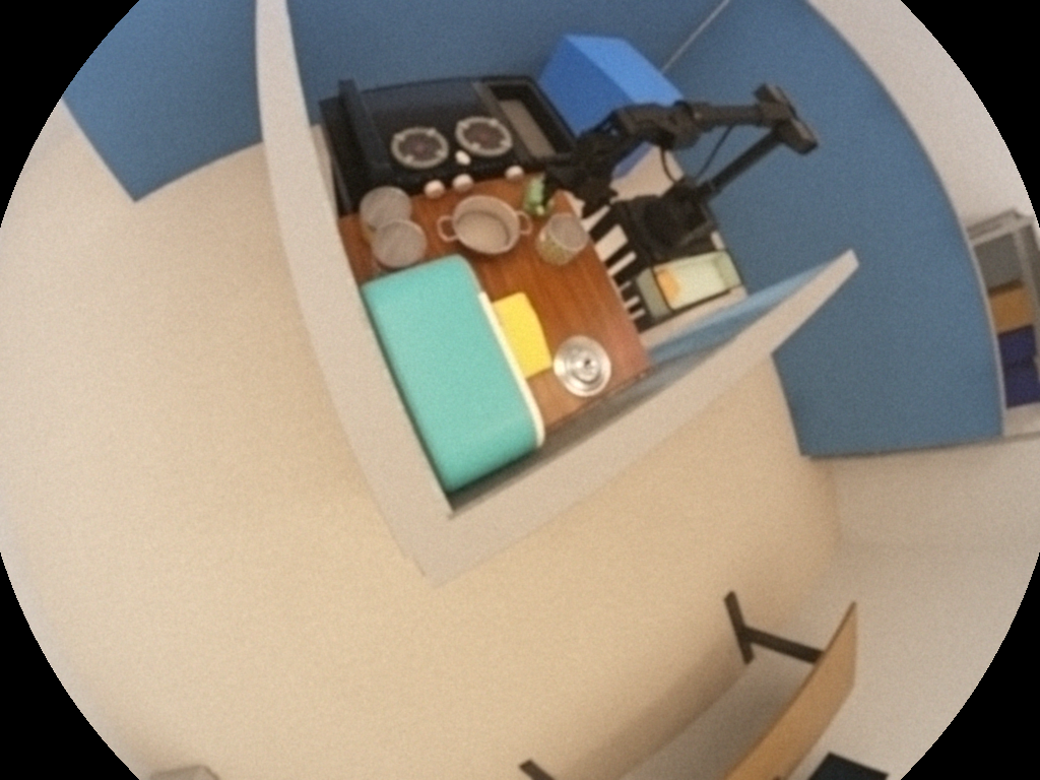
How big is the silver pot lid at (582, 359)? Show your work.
Real size ≈ 9.2 cm
Edges: (582, 336), (582, 397)
Size in the image = 397 − 336 = 61 px
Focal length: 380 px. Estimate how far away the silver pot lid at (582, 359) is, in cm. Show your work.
Depth = focal length × real size ÷ size in the image = 380 × 9.2 ÷ 61 = 57.3 cm
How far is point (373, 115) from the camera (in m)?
0.474
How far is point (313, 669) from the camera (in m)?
0.863
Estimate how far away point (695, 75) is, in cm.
137.9
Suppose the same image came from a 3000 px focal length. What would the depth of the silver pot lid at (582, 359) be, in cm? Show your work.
Depth = focal length × real size ÷ size in the image = 3000 × 9.2 ÷ 61 = 452.5 cm
